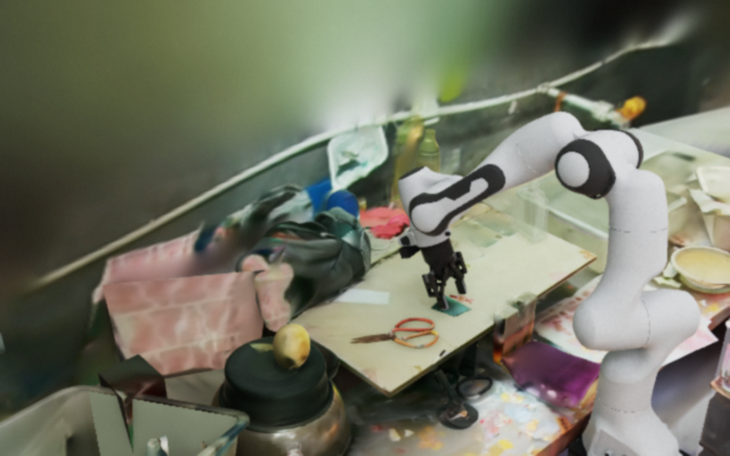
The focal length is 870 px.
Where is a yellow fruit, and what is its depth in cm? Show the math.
Position in the image: (292, 356)
Edges: (291, 323), (291, 369)
Size in the image = 369 - 323 = 46 px
Actual size ≈ 9.6 cm
Distance from the camera = focal length · actual size / size in the image = 870 · 9.6 / 46 = 181.6 cm
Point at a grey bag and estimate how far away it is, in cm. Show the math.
Position in the image: (303, 250)
Edges: (255, 290), (360, 225)
Size in the image = √((360 - 255)² + (290 - 225)²) = 123 px
Actual size ≈ 31.7 cm
Distance from the camera = focal length · actual size / size in the image = 870 · 31.7 / 123 = 224.2 cm
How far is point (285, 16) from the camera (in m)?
2.097
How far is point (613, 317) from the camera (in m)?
1.675
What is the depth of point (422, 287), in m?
2.209
